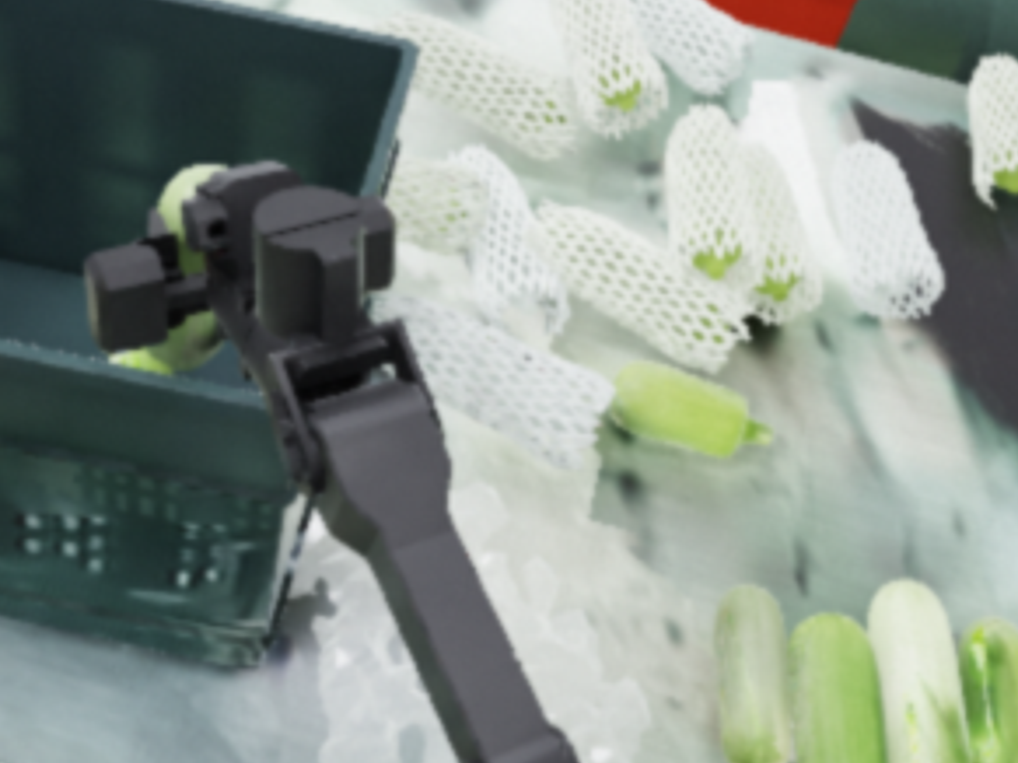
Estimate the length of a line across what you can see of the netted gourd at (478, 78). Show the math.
True size ≈ 8.2 cm
Opposite edges: (460, 115), (495, 45)
Size in the image = √((495 - 460)² + (115 - 45)²) = 78 px
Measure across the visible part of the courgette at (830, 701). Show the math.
True size ≈ 7.4 cm
Opposite edges: (791, 705), (884, 697)
Size in the image = √((884 - 791)² + (705 - 697)²) = 93 px
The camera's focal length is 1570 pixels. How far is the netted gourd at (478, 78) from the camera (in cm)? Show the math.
Depth = focal length × true size / size in the image = 1570 × 8.2 / 78 = 165.1 cm
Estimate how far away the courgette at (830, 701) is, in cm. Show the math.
Depth = focal length × true size / size in the image = 1570 × 7.4 / 93 = 124.9 cm
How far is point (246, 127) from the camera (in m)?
1.374
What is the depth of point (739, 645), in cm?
127.5
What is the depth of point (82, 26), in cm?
132.7
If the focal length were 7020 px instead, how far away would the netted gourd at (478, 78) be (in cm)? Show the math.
Depth = focal length × true size / size in the image = 7020 × 8.2 / 78 = 738.0 cm
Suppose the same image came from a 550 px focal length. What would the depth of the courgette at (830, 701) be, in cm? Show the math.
Depth = focal length × true size / size in the image = 550 × 7.4 / 93 = 43.8 cm
